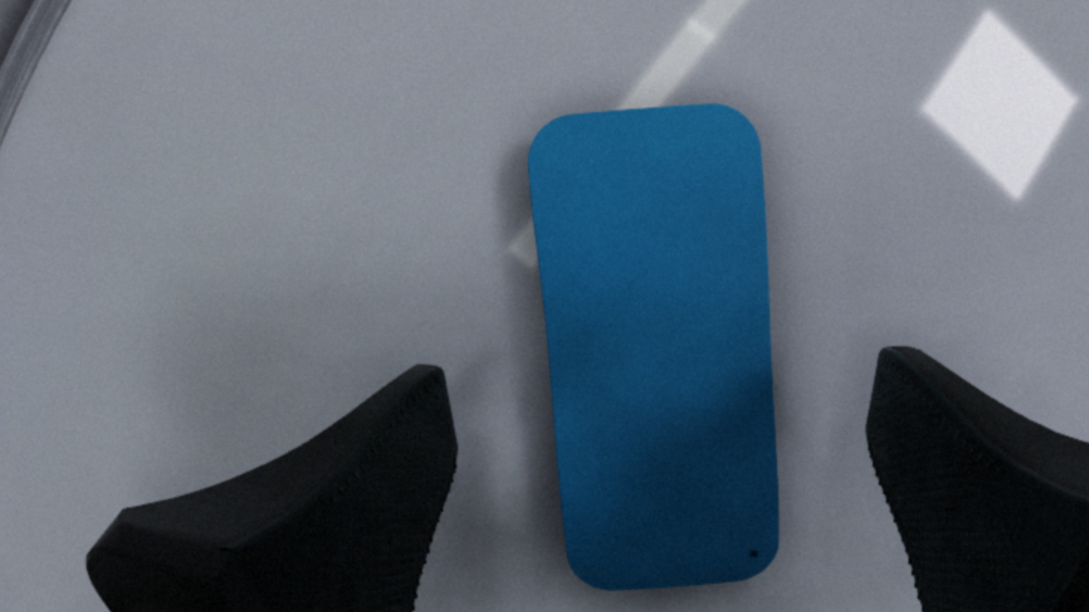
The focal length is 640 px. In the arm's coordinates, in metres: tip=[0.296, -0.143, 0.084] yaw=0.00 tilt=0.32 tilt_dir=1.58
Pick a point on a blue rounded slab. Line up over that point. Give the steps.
Blue rounded slab: pixel (676, 282)
Spot straight below the gripper: (660, 379)
Error right in the picture ≈ 0.004 m
Error up in the picture ≈ 0.021 m
Picture right, in the arm's axes = (cos(yaw), sin(yaw)) = (cos(0.00), sin(0.00)) = (1.000, 0.000)
Picture up, in the arm's axes = (-sin(yaw), cos(yaw)) = (0.000, 1.000)
Move = error right * picture right + error up * picture up = 0.004 * (1.000, 0.000) + 0.021 * (0.000, 1.000) = (0.004, 0.021) m
Target = tip + move = (0.296, -0.143) + (0.004, 0.021) = (0.300, -0.122) m
Length of the move = sqrt(0.004^2 + 0.021^2) = 0.021 m
Lined up already (within 0.02 m)? 0.021 >= 0.02, so no
